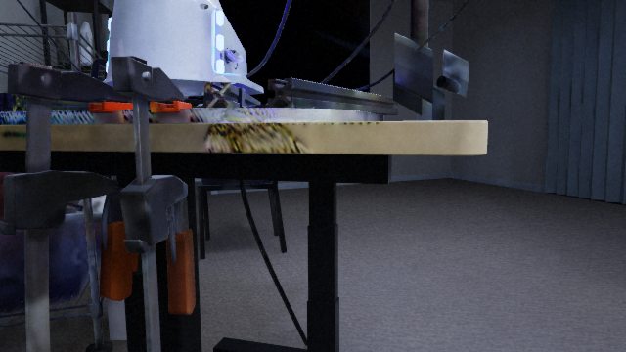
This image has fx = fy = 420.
Calculate the distance from the bar clamp at (x=143, y=204) to point (x=287, y=324). Give it in centimetres. -> approximately 141.8 cm
Could you tell me how far apart point (x=434, y=271) and point (x=162, y=211) really are (centimetres)? -> approximately 202.4 cm
Of point (x=434, y=271) and the bar clamp at (x=143, y=204), is the latter farther from the camera? -> no
Say which is more distant from the camera: point (x=305, y=42) or point (x=132, y=314). -> point (x=305, y=42)
Checking: how far is point (x=165, y=87) from my camera right now (centimetres)? -> approximately 33.7 cm
